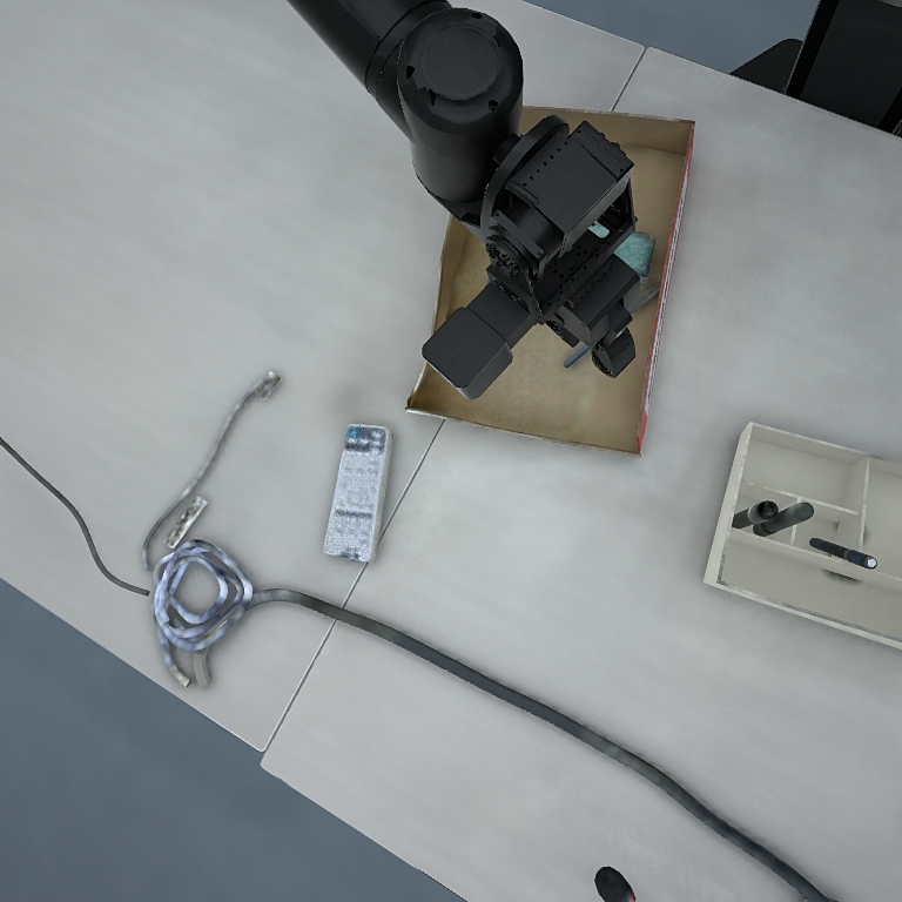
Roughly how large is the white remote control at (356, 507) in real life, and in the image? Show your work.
Actual size ≈ 13.8 cm
Endpoints: (348, 557), (370, 425)
Size in the image = √((370 − 348)² + (557 − 425)²) = 134 px
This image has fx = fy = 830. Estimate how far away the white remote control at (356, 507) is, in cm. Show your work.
Distance = focal length × actual size ÷ size in the image = 830 × 13.8 ÷ 134 = 85.5 cm
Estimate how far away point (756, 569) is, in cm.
79.7
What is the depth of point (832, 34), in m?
0.948
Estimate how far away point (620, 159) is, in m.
0.504
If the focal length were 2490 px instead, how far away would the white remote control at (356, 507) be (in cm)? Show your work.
Distance = focal length × actual size ÷ size in the image = 2490 × 13.8 ÷ 134 = 256.4 cm
